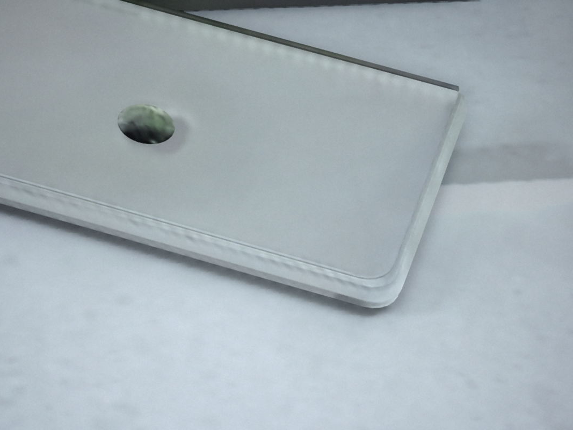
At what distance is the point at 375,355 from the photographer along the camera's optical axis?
29.56 inches

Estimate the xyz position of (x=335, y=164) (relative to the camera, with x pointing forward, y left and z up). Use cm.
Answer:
(77.4, -1.6, 1.6)

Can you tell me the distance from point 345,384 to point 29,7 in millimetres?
179

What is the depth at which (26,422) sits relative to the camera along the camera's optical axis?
718 millimetres

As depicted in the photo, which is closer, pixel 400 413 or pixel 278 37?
pixel 400 413

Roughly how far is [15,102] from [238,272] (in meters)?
0.092

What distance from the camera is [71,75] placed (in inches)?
31.22

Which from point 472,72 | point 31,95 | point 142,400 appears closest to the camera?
point 142,400

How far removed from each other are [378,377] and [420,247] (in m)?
0.060

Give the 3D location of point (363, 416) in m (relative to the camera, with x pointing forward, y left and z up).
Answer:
(0.733, -0.024, -0.062)

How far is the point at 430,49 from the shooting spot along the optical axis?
857 mm

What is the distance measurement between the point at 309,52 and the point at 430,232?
2.99 inches

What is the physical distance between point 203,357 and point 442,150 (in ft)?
0.360

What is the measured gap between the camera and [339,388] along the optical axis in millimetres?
740

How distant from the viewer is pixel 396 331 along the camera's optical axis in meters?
0.759

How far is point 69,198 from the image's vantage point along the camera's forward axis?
753mm

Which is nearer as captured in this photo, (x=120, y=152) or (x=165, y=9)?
(x=120, y=152)

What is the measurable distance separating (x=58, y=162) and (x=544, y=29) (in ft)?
0.673

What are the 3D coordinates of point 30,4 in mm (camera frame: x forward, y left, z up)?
(817, 87, 72)

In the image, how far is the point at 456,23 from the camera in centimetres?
86.8

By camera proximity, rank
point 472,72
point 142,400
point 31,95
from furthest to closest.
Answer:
point 472,72 → point 31,95 → point 142,400

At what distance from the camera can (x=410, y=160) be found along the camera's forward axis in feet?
2.554
